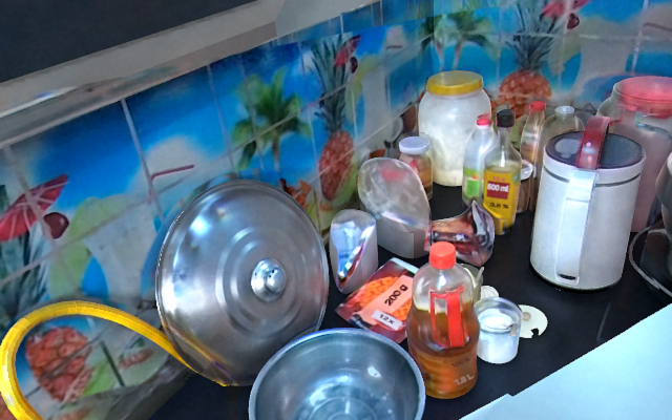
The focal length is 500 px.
> the camera and the surface at [303, 352] more than 2 m apart? Return a boolean.
False
> What's the camera depth reading for the yellow sauce bottle near [508, 159]?
~1.016 m
> Please identify which of the white cylindrical container near [581, 219] and the yellow gas hose near [16, 396] is nearest the camera.
The yellow gas hose
> Is it more than 1.8 m from the camera to the steel wok lid near [228, 261]? Return a boolean.
False
> Checking: how far is the surface at [418, 352] from the yellow sauce bottle near [508, 159]?
~0.473 m
